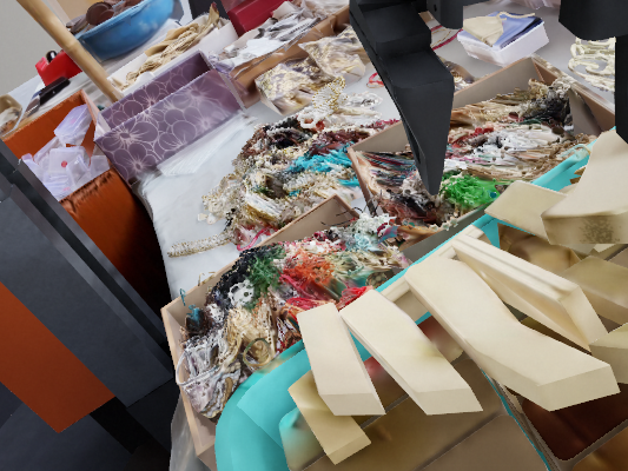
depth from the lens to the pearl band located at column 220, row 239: 84.9 cm
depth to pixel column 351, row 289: 48.4 cm
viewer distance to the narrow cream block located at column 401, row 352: 38.6 cm
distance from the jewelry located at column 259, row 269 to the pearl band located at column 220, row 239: 29.4 cm
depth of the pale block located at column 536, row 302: 36.9 cm
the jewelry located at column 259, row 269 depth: 56.6 cm
